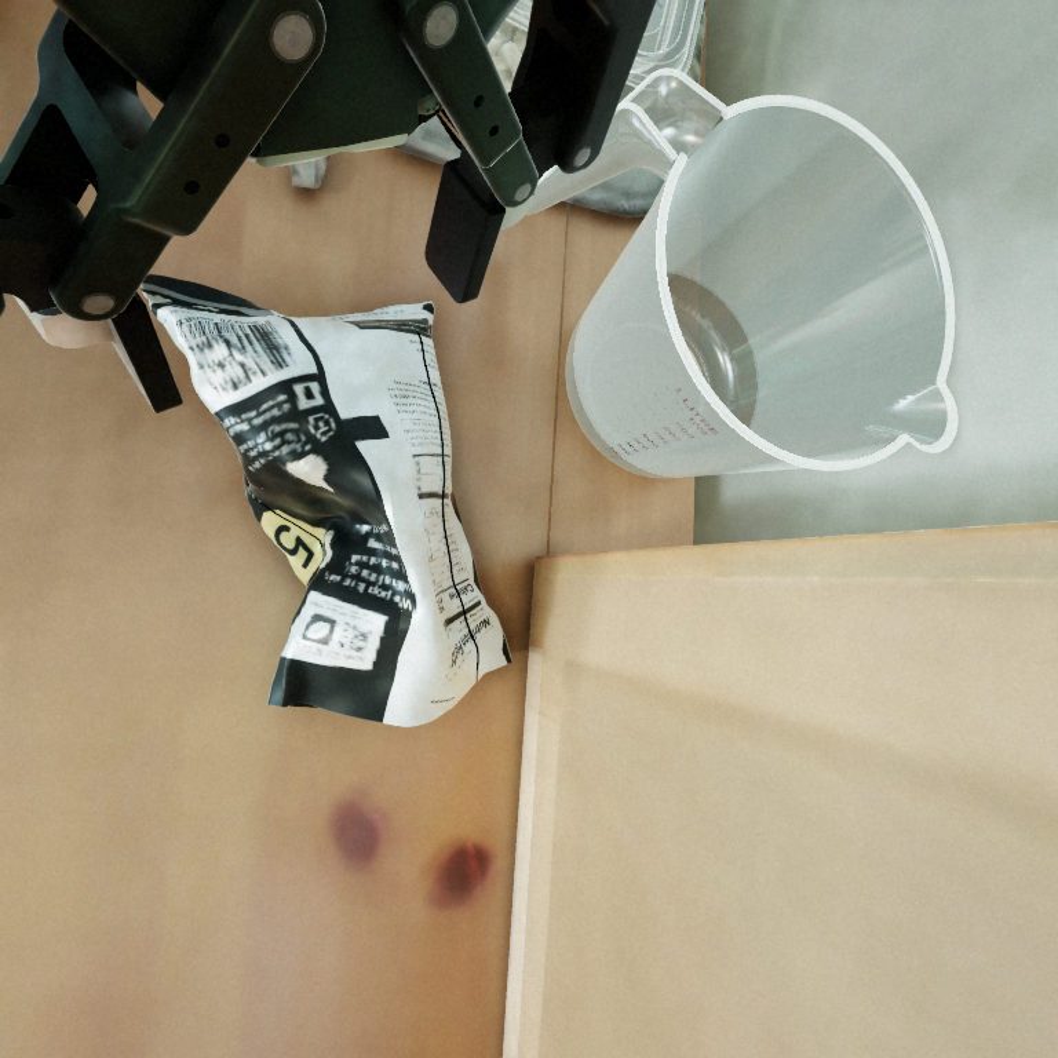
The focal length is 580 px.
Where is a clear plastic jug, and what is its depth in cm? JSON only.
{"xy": [795, 281], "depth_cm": 27.4}
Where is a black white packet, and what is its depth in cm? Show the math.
Position in the image: (369, 631)
Opposite edges: (293, 316), (418, 725)
Span in pixels = √((418 − 293)² + (725 − 316)²) = 428 px
Real span ≈ 15.0 cm
Depth = focal length × real span / span in pixels = 580 × 15.0 / 428 = 20.3 cm
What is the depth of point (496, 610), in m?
0.283
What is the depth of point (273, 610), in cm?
25.3
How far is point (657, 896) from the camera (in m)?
0.173
